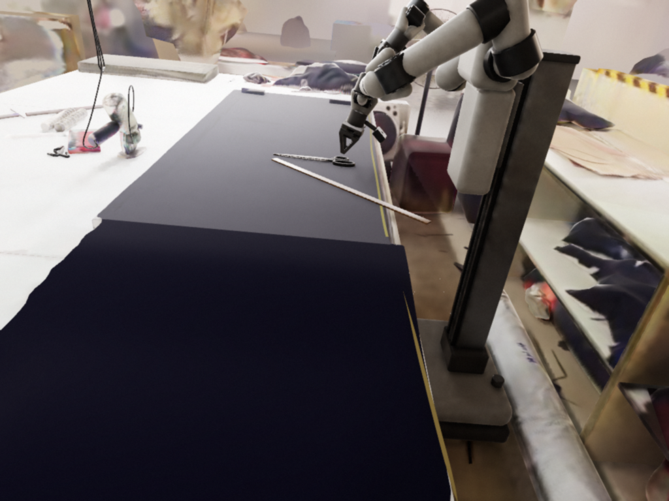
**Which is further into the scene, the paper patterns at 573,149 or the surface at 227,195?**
The paper patterns at 573,149

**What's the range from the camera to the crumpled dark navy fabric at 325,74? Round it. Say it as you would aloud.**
Two hundred eighty-one centimetres

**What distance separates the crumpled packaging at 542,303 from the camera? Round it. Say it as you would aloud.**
Two hundred twenty-eight centimetres

